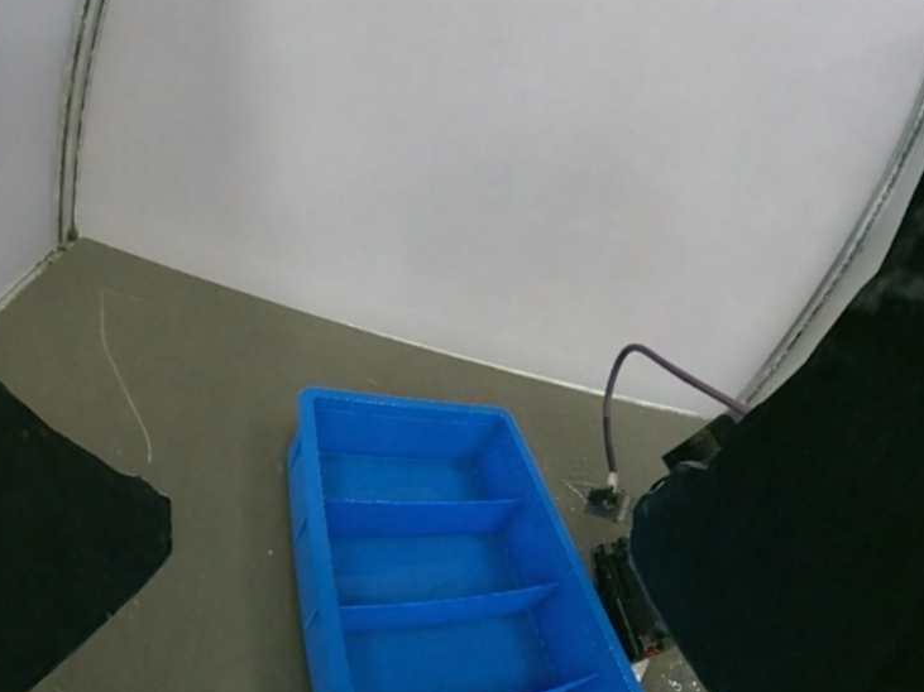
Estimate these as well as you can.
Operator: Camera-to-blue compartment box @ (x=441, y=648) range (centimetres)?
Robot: Roughly 28.6 cm.
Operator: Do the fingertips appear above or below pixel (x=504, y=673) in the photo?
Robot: In the photo, the fingertips are above pixel (x=504, y=673).
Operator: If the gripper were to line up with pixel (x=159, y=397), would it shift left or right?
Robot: Easy: left.
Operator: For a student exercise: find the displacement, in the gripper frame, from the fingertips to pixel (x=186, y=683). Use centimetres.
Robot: Estimate: 15.4 cm left, 21.7 cm down and 11.9 cm forward.
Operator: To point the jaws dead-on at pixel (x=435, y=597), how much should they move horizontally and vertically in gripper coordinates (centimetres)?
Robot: To line the gripper up with pixel (x=435, y=597) in its own frame, it should move 0.1 cm right and 21.4 cm down.
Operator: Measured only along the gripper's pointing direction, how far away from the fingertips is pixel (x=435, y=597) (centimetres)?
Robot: Looks like 24.7 cm.
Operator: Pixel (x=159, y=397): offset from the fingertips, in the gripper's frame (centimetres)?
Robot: The TCP reaches pixel (x=159, y=397) after a tool-frame translation of 25.6 cm left, 7.1 cm down and 30.6 cm forward.
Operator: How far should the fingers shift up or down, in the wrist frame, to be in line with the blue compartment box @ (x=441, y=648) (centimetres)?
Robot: It's 23.6 cm down.
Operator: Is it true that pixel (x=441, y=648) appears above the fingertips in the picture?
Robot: No.
